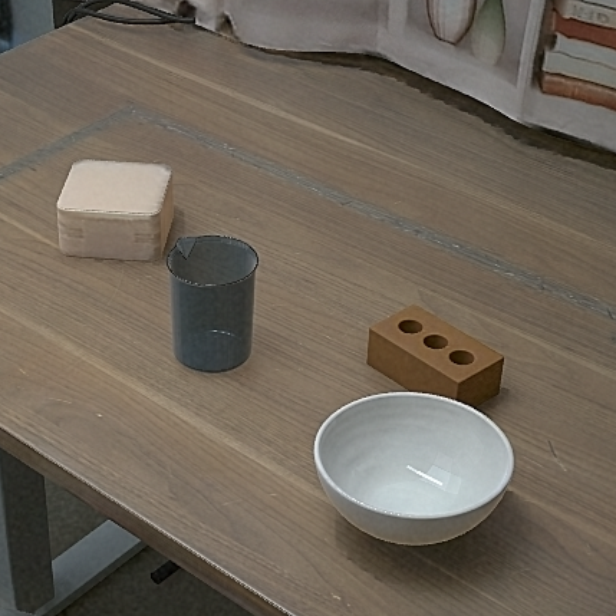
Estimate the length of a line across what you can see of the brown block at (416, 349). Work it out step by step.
Physical span ≈ 11.6 cm
Edges: (373, 324), (495, 396)
Span in pixels = √((495 - 373)² + (396 - 324)²) = 142 px
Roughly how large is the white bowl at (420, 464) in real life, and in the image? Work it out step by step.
Physical span ≈ 14.1 cm
Edges: (316, 468), (514, 468)
Span in pixels = 514 - 316 = 198 px
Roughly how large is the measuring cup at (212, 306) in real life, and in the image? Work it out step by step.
Physical span ≈ 11.6 cm
Edges: (212, 235), (212, 372)
Span in pixels = 372 - 235 = 137 px
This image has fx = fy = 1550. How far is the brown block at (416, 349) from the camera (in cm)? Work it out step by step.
Depth = focal length × physical span / span in pixels = 1550 × 11.6 / 142 = 126.6 cm
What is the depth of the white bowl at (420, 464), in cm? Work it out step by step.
Depth = focal length × physical span / span in pixels = 1550 × 14.1 / 198 = 110.4 cm
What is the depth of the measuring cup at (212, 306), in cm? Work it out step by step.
Depth = focal length × physical span / span in pixels = 1550 × 11.6 / 137 = 131.2 cm
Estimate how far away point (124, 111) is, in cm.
168.6
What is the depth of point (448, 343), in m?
1.269
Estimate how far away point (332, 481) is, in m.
1.103
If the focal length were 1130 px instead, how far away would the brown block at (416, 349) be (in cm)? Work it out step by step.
Depth = focal length × physical span / span in pixels = 1130 × 11.6 / 142 = 92.3 cm
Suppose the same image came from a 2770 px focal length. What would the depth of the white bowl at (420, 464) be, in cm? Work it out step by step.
Depth = focal length × physical span / span in pixels = 2770 × 14.1 / 198 = 197.3 cm
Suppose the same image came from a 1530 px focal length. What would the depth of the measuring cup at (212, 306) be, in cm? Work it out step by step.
Depth = focal length × physical span / span in pixels = 1530 × 11.6 / 137 = 129.5 cm
